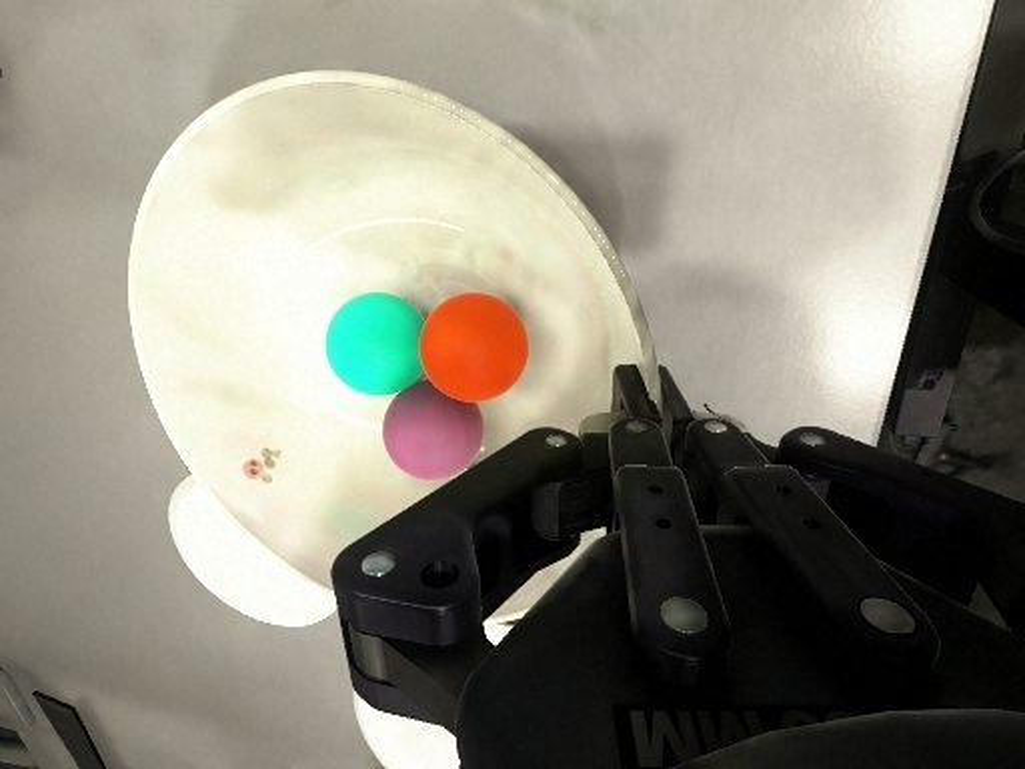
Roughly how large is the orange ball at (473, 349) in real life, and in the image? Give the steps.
Real span ≈ 3.8 cm
Edges: (473, 292), (473, 402)
Span in the image = 402 − 292 = 110 px
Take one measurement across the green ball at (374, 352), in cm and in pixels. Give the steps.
Real span ≈ 3.8 cm
Edges: (374, 292), (374, 396)
Span in the image = 396 − 292 = 104 px
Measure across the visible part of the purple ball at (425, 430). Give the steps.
Real span ≈ 3.7 cm
Edges: (386, 412), (476, 455)
Span in the image = √((476 − 386)² + (455 − 412)²) = 100 px
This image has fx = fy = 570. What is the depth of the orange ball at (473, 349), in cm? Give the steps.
Distance from the camera = focal length × real span ÷ span in the image = 570 × 3.8 ÷ 110 = 19.7 cm
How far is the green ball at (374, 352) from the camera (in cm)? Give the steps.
Distance from the camera = focal length × real span ÷ span in the image = 570 × 3.8 ÷ 104 = 20.8 cm
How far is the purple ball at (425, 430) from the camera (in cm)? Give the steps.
Distance from the camera = focal length × real span ÷ span in the image = 570 × 3.7 ÷ 100 = 21.1 cm
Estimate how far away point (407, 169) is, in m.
0.193
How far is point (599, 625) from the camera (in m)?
0.080
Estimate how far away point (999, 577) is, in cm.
9.0
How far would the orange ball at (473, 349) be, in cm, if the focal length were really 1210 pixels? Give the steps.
Distance from the camera = focal length × real span ÷ span in the image = 1210 × 3.8 ÷ 110 = 41.8 cm
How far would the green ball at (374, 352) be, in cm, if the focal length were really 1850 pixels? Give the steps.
Distance from the camera = focal length × real span ÷ span in the image = 1850 × 3.8 ÷ 104 = 67.6 cm
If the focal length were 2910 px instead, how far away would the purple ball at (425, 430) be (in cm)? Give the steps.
Distance from the camera = focal length × real span ÷ span in the image = 2910 × 3.7 ÷ 100 = 107.7 cm
